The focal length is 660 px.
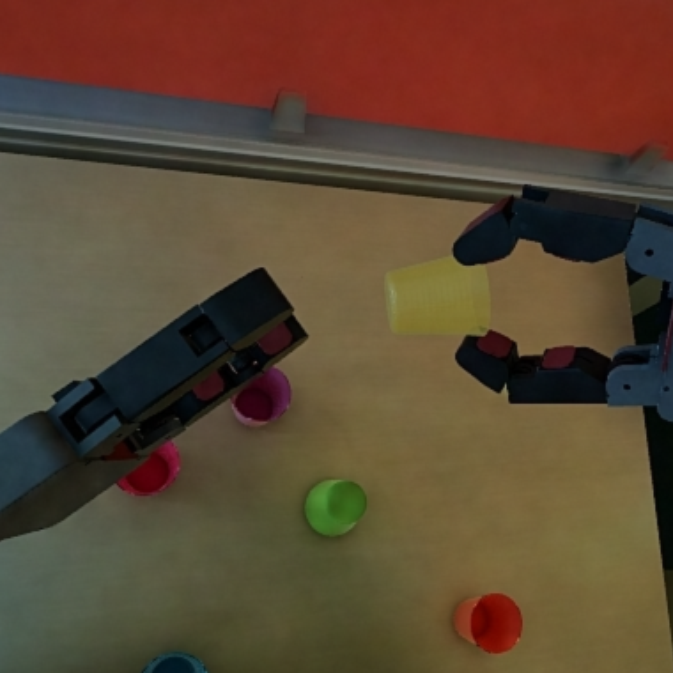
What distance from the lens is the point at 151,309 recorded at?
3.080 ft

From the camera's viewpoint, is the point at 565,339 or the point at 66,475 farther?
the point at 565,339

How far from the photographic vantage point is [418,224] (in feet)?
3.547

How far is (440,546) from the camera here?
2.985 ft

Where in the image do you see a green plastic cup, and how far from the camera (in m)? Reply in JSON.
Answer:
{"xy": [328, 505], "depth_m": 0.814}

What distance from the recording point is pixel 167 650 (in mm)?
796

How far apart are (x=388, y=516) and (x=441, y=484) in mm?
95

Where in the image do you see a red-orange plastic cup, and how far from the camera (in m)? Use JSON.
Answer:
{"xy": [484, 622], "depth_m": 0.882}

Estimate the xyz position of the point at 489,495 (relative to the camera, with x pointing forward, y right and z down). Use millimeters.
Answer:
(952, 234, 241)

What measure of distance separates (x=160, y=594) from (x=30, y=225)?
19.91 inches

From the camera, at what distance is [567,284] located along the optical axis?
111.1 cm

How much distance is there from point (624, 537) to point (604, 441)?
0.156m

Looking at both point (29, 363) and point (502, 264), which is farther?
point (502, 264)

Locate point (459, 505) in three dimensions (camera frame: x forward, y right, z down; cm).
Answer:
(93.7, 18.6, 25.2)

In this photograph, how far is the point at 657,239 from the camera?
46.6 centimetres

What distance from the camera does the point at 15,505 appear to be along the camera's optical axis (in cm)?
48.5

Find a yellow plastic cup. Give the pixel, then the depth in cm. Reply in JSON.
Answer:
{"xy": [431, 301], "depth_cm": 55.8}

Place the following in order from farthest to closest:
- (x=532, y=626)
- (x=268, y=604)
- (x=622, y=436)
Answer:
(x=622, y=436) → (x=532, y=626) → (x=268, y=604)

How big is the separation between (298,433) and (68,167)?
474 millimetres

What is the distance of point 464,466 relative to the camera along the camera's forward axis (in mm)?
959
